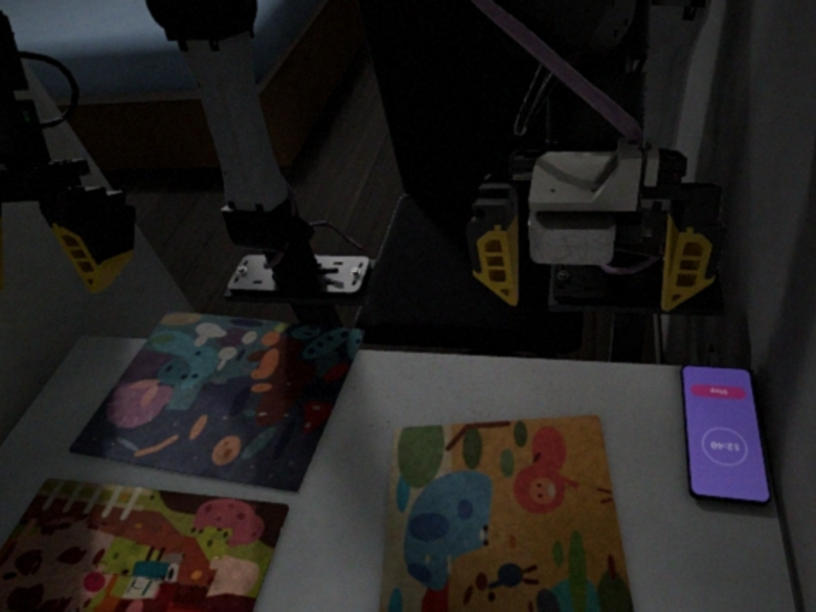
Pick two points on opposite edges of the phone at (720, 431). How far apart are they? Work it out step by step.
Actual size: about 7.6 cm
Edge pixels: (684, 436), (759, 427)
Size in pixels = sqrt((759 - 684)^2 + (436 - 427)^2) = 76 px
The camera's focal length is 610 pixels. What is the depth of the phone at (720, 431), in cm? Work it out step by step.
Distance from the camera = focal length * actual size / size in pixels = 610 * 7.6 / 76 = 61.0 cm
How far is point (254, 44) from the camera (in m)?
2.159
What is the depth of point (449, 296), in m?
1.228
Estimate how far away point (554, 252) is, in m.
0.303
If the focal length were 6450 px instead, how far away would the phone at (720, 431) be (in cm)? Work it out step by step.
Distance from the camera = focal length * actual size / size in pixels = 6450 * 7.6 / 76 = 645.0 cm
